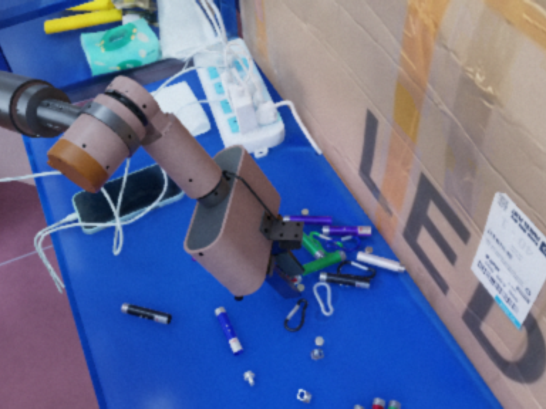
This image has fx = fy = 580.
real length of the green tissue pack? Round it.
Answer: 12 centimeters
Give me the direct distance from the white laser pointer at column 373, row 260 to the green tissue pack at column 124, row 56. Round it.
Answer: 56 centimeters
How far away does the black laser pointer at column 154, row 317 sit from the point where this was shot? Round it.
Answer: 71 centimeters
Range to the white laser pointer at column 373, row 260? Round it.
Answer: 74 centimeters
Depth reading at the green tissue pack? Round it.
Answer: 100 centimeters
